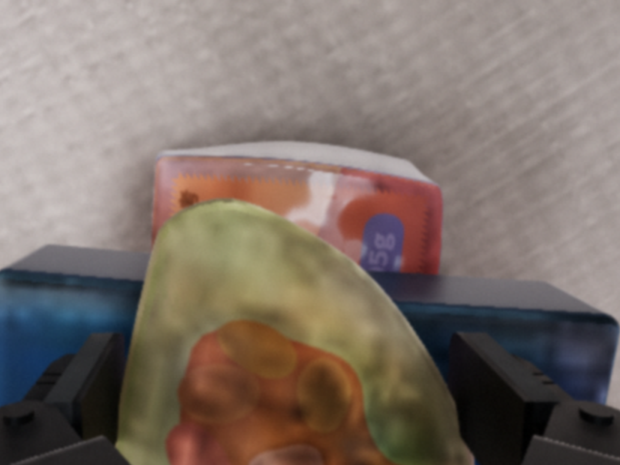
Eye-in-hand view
How far is the point at (x=164, y=230) located from the point at (x=398, y=170) (cm)? Round it.
~11 cm
How far is the point at (x=395, y=224) located from the point at (x=529, y=456) (cm)? Round it.
~12 cm
How far is the point at (x=194, y=222) located from the point at (x=394, y=218) (cm)? Round it.
~8 cm
